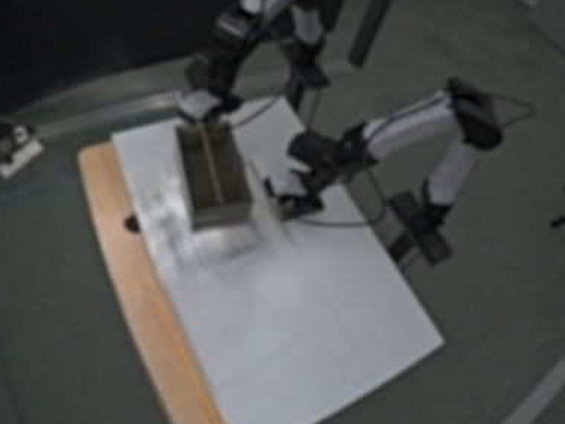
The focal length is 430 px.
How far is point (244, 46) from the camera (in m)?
0.78
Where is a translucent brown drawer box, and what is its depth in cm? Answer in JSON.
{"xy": [210, 200], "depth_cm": 84.9}
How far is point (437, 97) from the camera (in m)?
0.74
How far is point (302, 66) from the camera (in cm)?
127.9
